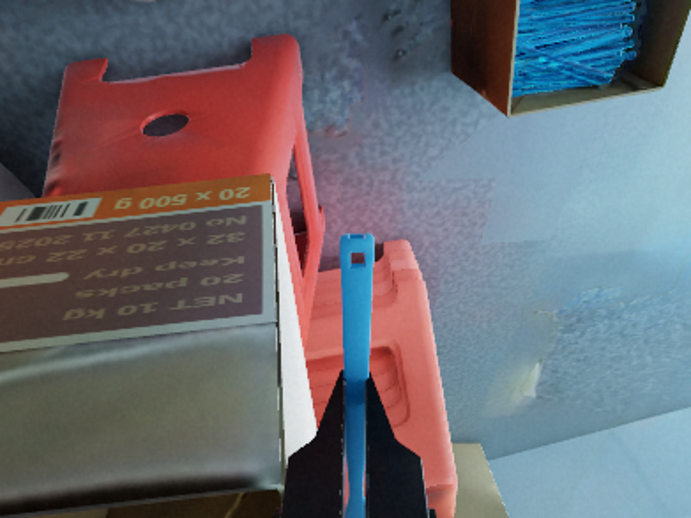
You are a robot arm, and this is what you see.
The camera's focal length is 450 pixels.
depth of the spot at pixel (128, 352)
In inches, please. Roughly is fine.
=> About 8 inches.
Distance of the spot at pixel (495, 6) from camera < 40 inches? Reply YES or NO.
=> YES.
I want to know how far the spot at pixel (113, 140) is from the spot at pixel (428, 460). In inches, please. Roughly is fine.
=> About 20 inches.
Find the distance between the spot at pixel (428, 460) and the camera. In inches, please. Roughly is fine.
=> About 22 inches.
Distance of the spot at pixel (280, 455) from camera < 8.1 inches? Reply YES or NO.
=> YES.
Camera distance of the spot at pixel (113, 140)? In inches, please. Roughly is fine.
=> About 18 inches.
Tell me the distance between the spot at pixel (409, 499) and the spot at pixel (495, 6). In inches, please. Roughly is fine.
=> About 21 inches.
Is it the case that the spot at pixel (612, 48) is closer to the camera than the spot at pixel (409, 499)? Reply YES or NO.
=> NO.
